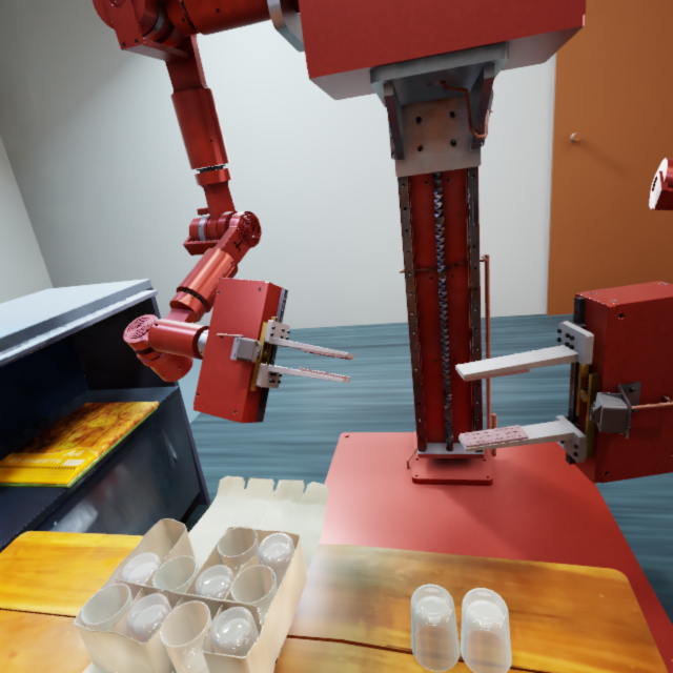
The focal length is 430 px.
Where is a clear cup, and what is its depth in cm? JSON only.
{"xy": [489, 619], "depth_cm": 40.3}
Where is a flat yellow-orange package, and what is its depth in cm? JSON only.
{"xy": [67, 445], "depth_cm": 94.2}
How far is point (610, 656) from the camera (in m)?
0.421
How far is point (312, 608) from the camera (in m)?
0.510
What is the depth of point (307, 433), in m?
1.701
